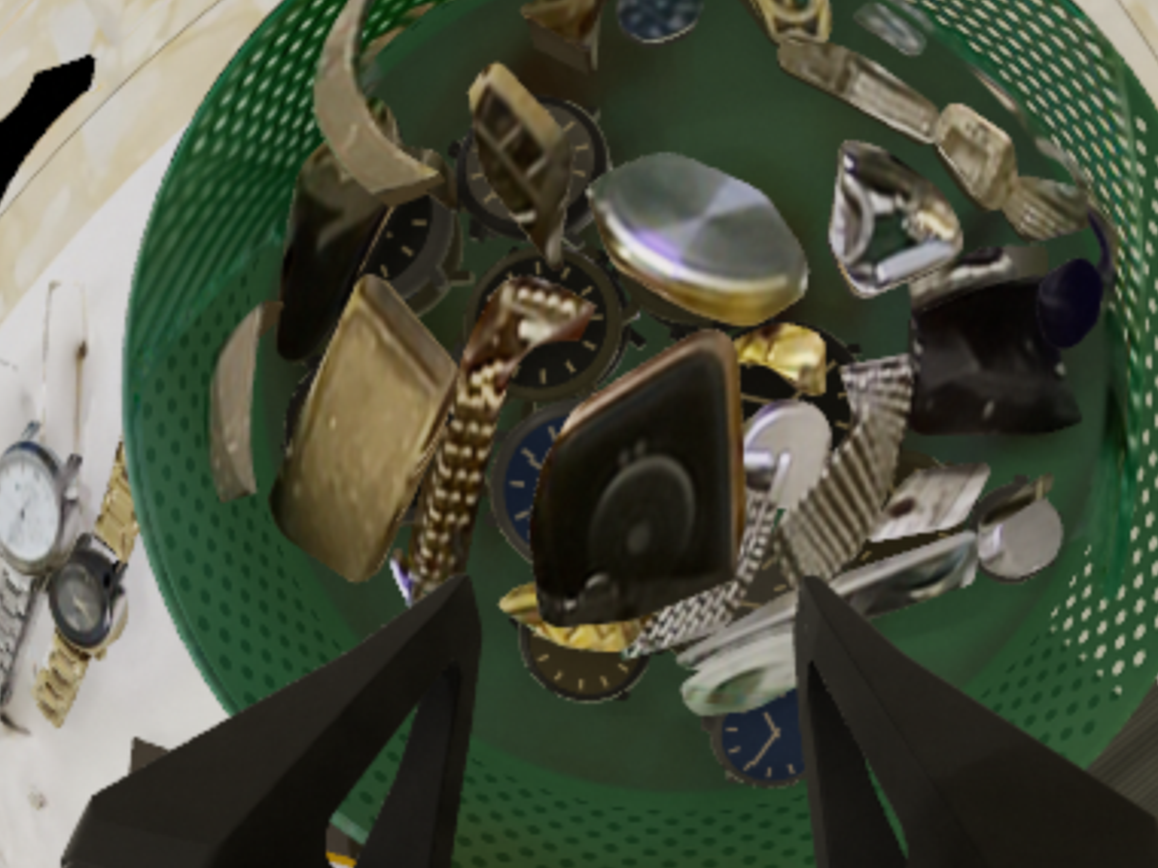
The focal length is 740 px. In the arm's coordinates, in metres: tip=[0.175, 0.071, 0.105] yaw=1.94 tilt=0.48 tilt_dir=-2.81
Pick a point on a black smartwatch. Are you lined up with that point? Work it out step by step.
Black smartwatch: pixel (647, 534)
Where the gripper would land: (638, 577)
Gap right in the picture ≈ 0.001 m
Gap up in the picture ≈ 0.009 m
Picture right, in the arm's axes = (cos(yaw), sin(yaw)) = (cos(1.94), sin(1.94)) = (-0.361, 0.933)
Picture up, in the arm's axes = (-sin(yaw), cos(yaw)) = (-0.933, -0.361)
Move = gap right × picture right + gap up × picture up = 0.001 × (-0.361, 0.933) + 0.009 × (-0.933, -0.361) = (-0.009, -0.002) m
Goal = tip + move = (0.175, 0.071) + (-0.009, -0.002) = (0.166, 0.069) m
Distance to move = √((-0.009)² + (-0.002)²) = 0.009 m
Lined up (within 0.02 m)? 0.009 < 0.02, so yes
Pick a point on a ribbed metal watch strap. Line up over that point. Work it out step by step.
Ribbed metal watch strap: pixel (839, 488)
Where the gripper would land: (638, 577)
Gap right in the picture ≈ 0.044 m
Gap up in the picture ≈ 0.016 m
Picture right, in the arm's axes = (cos(yaw), sin(yaw)) = (cos(1.94), sin(1.94)) = (-0.361, 0.933)
Picture up, in the arm's axes = (-sin(yaw), cos(yaw)) = (-0.933, -0.361)
Move = gap right × picture right + gap up × picture up = 0.044 × (-0.361, 0.933) + 0.016 × (-0.933, -0.361) = (-0.031, 0.035) m
Goal = tip + move = (0.175, 0.071) + (-0.031, 0.035) = (0.144, 0.106) m
Distance to move = √((-0.031)² + 0.035²) = 0.047 m
Lined up before the move (within 0.02 m)? 0.047 ≥ 0.02, so no
